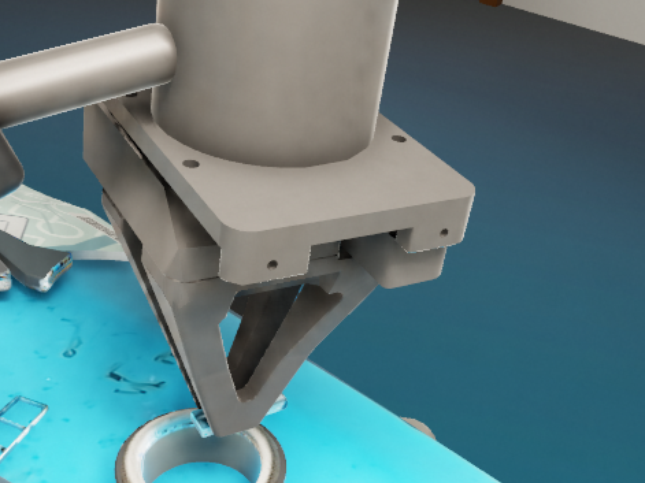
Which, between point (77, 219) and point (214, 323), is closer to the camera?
point (214, 323)

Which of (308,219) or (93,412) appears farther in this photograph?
(93,412)

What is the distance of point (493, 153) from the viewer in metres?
2.155

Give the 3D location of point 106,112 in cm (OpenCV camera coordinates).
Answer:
(-5.6, -3.3, 24.3)

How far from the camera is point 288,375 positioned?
0.279 metres

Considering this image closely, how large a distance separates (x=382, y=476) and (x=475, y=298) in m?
1.390

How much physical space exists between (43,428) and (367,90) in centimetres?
18.3

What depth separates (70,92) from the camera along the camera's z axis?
203mm

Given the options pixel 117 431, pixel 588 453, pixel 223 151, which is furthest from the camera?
pixel 588 453

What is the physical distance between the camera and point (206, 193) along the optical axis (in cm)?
20.2

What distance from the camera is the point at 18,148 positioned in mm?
2005

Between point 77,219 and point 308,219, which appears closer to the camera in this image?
point 308,219

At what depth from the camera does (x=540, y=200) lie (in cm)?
199.7

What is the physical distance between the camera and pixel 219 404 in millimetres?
272

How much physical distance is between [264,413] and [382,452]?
0.221 ft

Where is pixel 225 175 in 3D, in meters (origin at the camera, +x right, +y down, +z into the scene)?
(-0.022, -0.015, 0.210)

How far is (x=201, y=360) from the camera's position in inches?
9.88

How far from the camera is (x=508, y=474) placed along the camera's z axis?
4.437 ft

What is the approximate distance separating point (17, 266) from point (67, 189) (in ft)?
5.106

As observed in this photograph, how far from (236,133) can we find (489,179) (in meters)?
1.884

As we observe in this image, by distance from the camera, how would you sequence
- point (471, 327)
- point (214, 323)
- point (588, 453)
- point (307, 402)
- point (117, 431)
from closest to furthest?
point (214, 323), point (117, 431), point (307, 402), point (588, 453), point (471, 327)

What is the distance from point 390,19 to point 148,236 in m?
0.078

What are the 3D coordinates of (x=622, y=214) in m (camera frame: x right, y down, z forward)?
(0.630, -0.058, 1.977)
